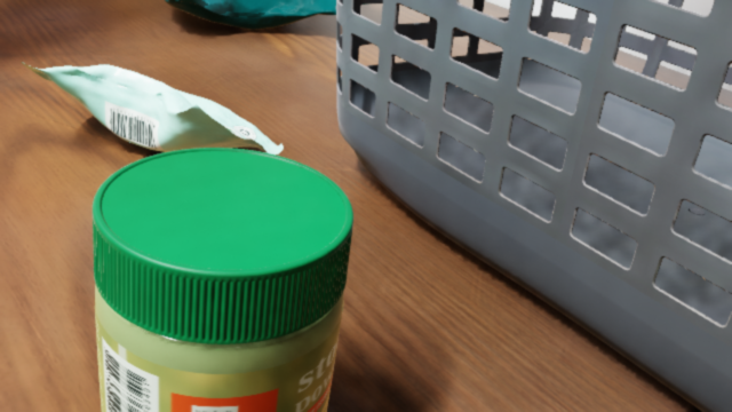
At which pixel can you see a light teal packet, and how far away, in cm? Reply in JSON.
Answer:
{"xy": [197, 123], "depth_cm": 33.7}

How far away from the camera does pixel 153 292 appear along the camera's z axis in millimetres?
163

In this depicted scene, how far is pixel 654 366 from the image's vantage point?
26.0 cm

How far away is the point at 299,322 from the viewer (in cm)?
17.5

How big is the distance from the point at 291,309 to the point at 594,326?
15.3cm

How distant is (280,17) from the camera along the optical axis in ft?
1.994

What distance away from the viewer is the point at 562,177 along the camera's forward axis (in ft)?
0.867

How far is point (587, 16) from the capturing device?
0.495m

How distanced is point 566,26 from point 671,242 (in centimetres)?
29.9

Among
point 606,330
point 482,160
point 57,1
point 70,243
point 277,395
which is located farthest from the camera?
point 57,1

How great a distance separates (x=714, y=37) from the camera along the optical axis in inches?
8.05

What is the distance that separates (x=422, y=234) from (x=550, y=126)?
4.21 inches

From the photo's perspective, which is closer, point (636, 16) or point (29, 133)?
point (636, 16)

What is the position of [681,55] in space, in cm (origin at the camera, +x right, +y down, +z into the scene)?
(20.1, -9.6, 46.0)

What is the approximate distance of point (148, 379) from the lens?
17.5 centimetres

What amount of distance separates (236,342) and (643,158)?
145mm

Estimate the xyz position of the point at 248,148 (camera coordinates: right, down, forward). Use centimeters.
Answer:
(-6.6, -3.3, 40.9)

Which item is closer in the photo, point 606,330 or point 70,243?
point 606,330
